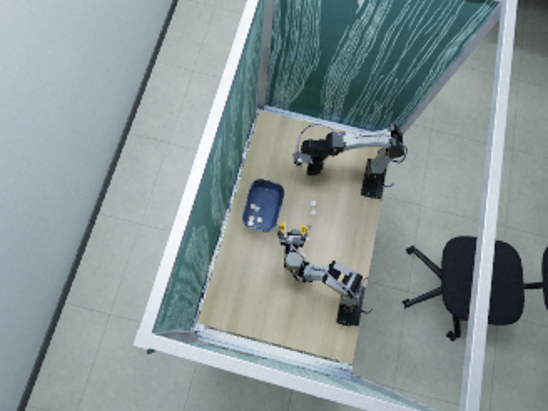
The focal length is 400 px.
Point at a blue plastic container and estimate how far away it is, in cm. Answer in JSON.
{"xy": [266, 201], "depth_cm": 194.9}
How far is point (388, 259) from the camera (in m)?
2.675
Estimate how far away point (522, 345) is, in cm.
257.0
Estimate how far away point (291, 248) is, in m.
1.689
